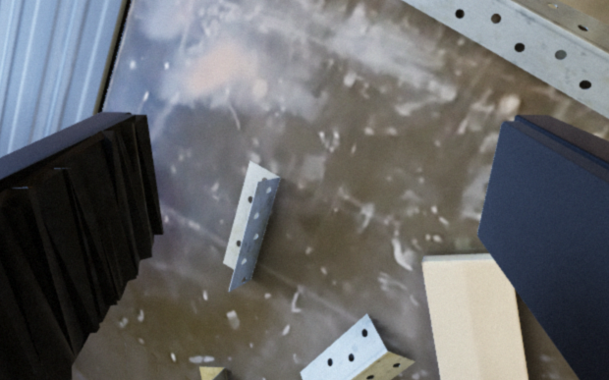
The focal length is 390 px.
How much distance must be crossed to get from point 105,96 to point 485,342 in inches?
15.39

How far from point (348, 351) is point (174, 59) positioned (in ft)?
0.919

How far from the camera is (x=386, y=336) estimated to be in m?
0.290

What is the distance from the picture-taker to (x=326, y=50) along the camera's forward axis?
11.06 inches

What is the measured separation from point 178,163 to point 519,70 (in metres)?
0.273

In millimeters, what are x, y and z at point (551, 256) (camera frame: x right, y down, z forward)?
(39, 10, 61)

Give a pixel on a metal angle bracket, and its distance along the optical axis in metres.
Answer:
[374,358], 0.274 metres

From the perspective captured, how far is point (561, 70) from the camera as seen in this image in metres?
0.217

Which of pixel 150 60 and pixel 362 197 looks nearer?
pixel 362 197

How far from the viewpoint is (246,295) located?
33.7 cm

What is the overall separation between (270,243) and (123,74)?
0.212 metres

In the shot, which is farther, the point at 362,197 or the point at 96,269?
the point at 362,197

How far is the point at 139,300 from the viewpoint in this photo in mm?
392

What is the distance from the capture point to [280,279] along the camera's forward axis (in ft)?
1.053

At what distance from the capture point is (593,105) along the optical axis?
0.218 metres

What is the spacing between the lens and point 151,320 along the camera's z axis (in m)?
0.389

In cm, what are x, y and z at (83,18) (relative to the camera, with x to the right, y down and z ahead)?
(-21.5, -16.6, 37.5)

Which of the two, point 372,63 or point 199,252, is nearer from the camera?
point 372,63
